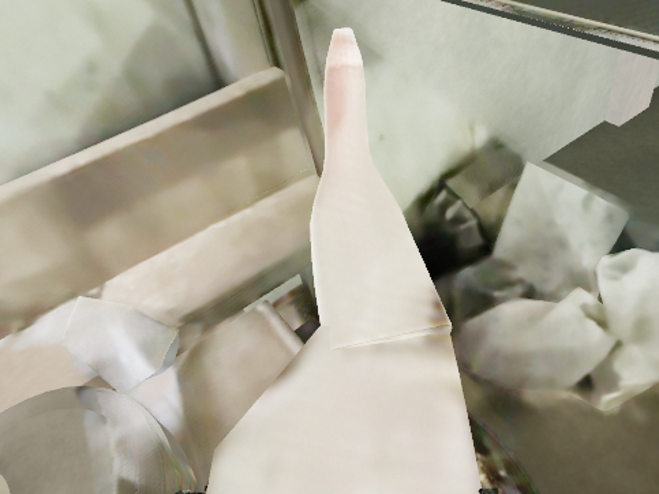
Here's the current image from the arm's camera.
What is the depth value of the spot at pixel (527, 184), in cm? around 82.5 cm
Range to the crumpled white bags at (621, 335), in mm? around 659 mm
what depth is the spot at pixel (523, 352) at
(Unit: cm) around 69.3 cm
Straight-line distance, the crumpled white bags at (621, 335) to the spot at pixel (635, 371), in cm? around 6.1 cm
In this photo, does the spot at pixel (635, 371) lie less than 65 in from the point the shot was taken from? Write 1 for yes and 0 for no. 1
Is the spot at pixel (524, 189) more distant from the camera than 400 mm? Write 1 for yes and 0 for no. 1
